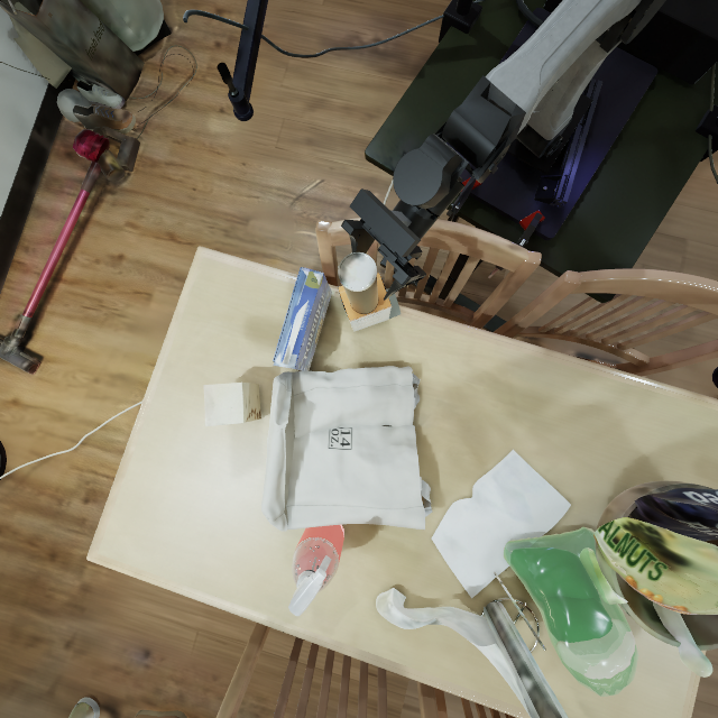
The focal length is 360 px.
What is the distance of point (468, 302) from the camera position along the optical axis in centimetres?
147.2

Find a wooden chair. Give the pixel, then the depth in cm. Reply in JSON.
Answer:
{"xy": [467, 235], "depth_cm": 71.0}

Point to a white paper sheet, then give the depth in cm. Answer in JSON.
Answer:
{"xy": [519, 509], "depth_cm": 75.9}

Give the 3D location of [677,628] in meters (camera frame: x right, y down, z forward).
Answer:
(0.564, 0.478, 0.631)

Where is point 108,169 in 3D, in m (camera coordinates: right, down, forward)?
(-1.123, -0.847, 1.595)

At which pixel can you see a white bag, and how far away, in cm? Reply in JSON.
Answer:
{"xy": [328, 477], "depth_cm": 70.4}

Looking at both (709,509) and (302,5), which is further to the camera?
(302,5)

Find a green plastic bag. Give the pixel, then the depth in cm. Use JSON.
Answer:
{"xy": [567, 561], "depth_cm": 67.2}

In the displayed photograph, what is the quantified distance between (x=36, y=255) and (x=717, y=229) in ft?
10.075

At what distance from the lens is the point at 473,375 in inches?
31.14

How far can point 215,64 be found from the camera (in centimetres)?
171.6

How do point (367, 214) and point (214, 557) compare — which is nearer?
point (367, 214)

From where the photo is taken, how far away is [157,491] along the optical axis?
796 mm

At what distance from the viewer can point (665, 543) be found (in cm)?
50.7

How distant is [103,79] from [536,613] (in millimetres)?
2474

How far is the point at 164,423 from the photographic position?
809 mm

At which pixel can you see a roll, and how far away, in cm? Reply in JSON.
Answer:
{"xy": [531, 692], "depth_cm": 52.8}

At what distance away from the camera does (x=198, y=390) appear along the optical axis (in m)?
0.813

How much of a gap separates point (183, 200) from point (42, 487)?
143.0cm

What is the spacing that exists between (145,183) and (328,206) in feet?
2.874

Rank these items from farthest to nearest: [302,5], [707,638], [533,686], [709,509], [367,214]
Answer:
1. [302,5]
2. [707,638]
3. [533,686]
4. [709,509]
5. [367,214]

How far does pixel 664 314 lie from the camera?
805 mm
